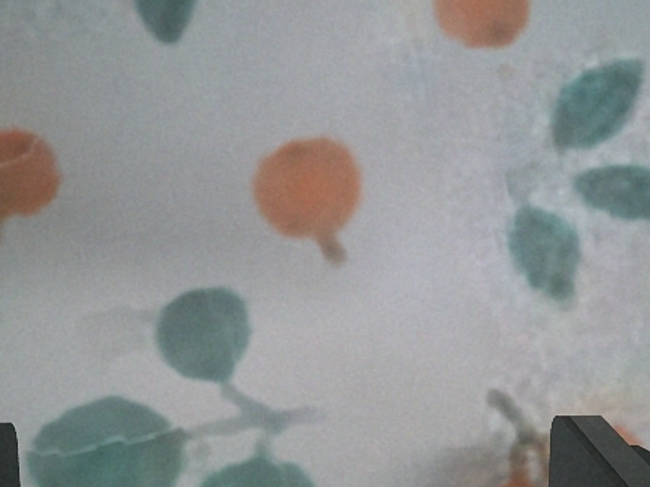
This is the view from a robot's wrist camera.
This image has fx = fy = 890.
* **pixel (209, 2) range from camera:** 8.4 inches.
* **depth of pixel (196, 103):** 8.4 inches.
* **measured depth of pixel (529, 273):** 8.7 inches.
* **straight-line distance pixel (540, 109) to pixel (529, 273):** 1.6 inches.
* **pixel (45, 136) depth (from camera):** 8.4 inches.
